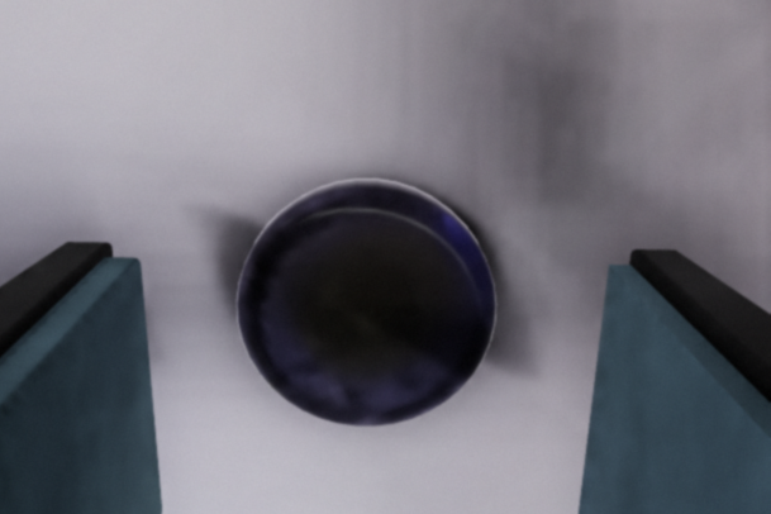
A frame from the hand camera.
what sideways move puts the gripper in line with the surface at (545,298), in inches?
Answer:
Right 0.9 in
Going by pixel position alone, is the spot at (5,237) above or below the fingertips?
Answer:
Above
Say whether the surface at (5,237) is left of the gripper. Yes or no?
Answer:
Yes
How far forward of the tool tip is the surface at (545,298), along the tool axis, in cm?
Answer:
About 2.6 cm
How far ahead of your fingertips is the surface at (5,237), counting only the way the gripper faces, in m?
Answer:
About 0.027 m
